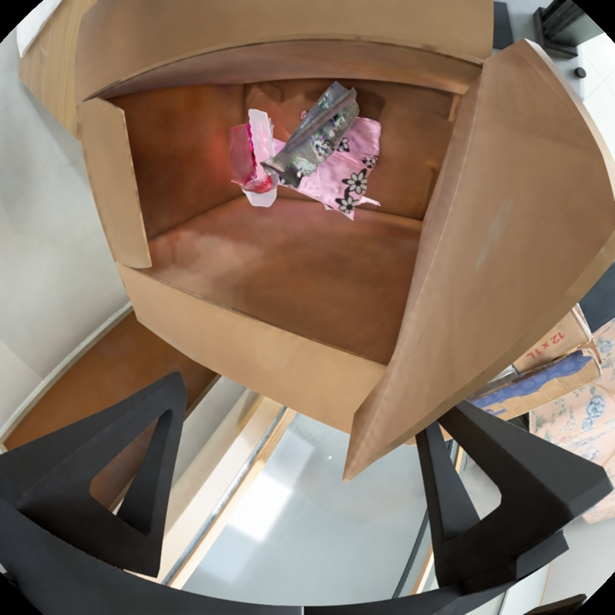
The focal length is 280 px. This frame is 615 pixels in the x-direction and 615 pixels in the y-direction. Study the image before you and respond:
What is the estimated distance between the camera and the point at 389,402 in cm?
11.0

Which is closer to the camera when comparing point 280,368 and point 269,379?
point 280,368

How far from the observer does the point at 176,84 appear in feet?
0.88

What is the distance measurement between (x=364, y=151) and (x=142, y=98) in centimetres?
34.9

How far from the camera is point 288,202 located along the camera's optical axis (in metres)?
0.52

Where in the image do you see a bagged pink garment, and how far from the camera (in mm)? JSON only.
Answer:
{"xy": [250, 151], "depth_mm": 404}

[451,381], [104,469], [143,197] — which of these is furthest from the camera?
[104,469]

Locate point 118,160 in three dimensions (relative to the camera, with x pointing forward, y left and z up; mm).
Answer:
(201, 184, 143)

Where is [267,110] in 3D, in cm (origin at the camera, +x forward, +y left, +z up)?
(42.7, 7.4, 36.7)

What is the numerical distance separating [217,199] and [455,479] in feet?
1.81

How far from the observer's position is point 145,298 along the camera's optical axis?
35.3 centimetres

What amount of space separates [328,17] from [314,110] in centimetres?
27.6

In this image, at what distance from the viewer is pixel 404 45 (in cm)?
7.9

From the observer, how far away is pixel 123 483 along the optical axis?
1236 millimetres

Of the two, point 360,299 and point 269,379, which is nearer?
point 360,299

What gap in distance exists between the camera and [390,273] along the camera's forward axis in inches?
12.57

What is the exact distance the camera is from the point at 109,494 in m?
1.15

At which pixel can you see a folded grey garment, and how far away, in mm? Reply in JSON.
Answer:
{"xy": [329, 131], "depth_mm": 341}

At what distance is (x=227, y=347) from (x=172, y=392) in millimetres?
230
